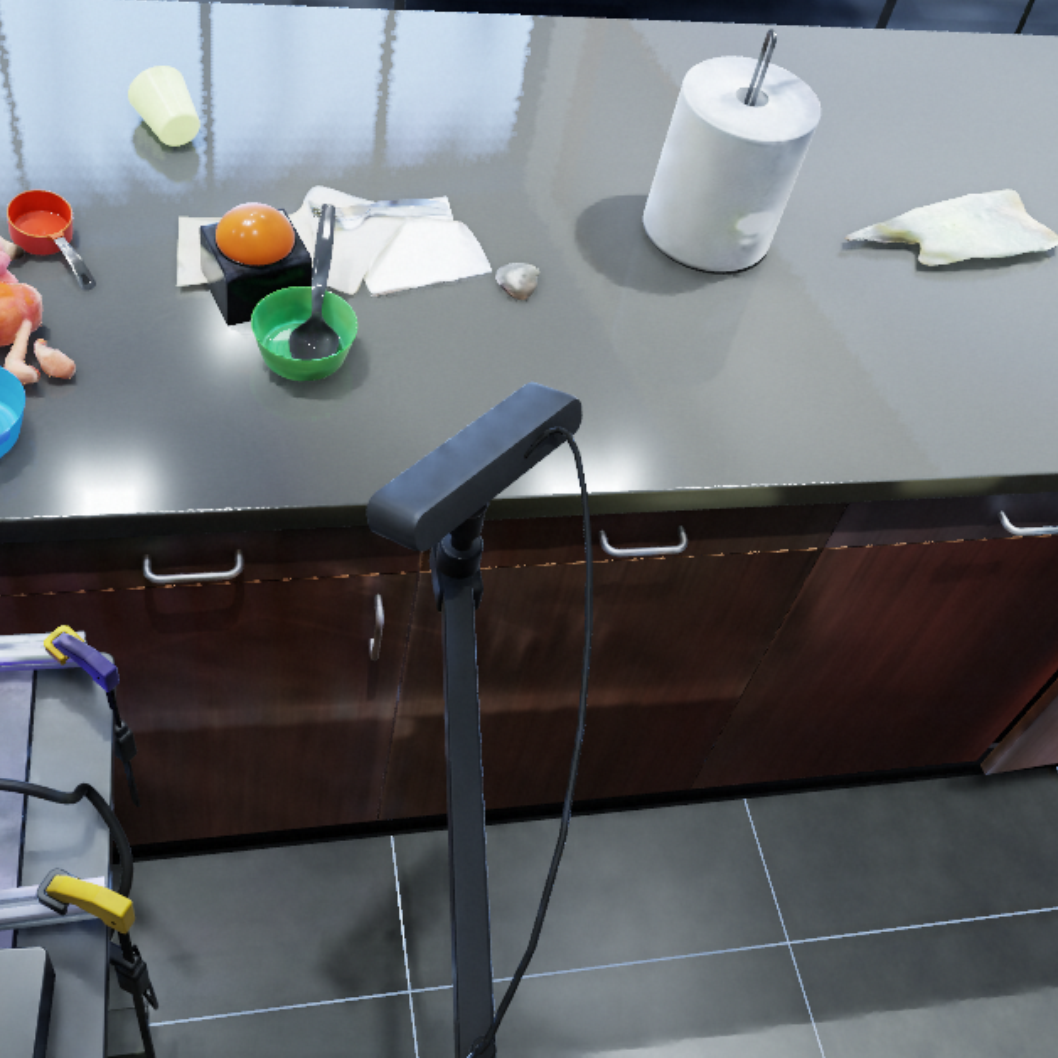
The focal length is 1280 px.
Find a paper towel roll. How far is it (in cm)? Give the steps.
Position in the image: (703, 224)
Endpoints: (664, 143), (793, 186)
Size in pixels = √((793 − 664)² + (186 − 143)²) = 136 px
Actual size ≈ 16.8 cm
Distance from the camera = focal length × actual size / size in pixels = 1280 × 16.8 / 136 = 158.1 cm
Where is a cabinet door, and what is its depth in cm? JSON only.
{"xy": [981, 629], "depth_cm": 182.6}
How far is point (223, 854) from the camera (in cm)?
198.6
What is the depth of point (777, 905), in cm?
206.1
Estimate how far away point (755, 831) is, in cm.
214.1
